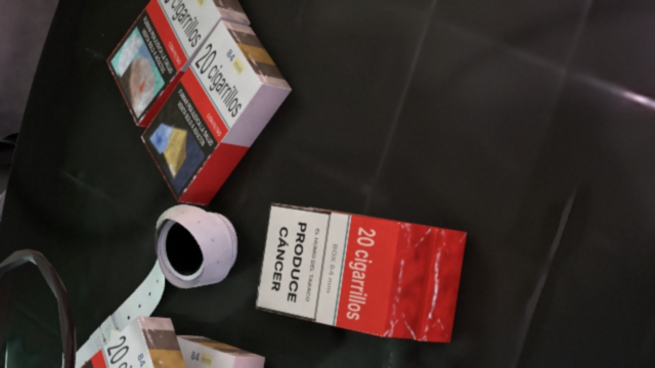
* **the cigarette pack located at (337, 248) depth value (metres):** 0.766
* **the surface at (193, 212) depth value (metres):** 0.871
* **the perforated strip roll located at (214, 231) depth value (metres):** 0.867
